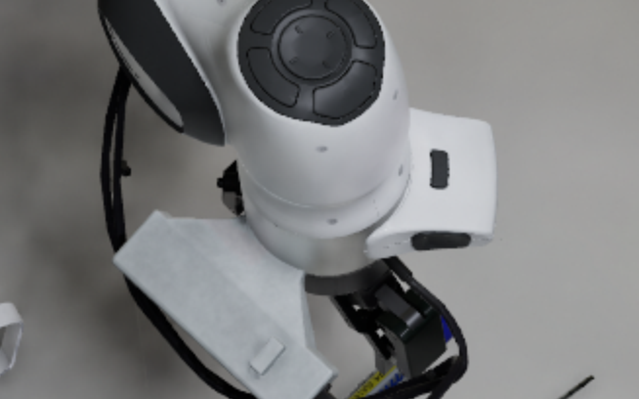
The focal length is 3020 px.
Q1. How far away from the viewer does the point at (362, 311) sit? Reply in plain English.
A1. Somewhere near 1.65 meters.

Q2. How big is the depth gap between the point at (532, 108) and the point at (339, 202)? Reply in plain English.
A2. by 0.53 meters

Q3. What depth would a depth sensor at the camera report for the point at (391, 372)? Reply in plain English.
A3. I'd estimate 1.85 meters.

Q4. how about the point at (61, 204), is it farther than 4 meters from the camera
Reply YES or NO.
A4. NO.

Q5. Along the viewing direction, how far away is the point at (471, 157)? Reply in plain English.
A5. The depth is 1.54 meters.

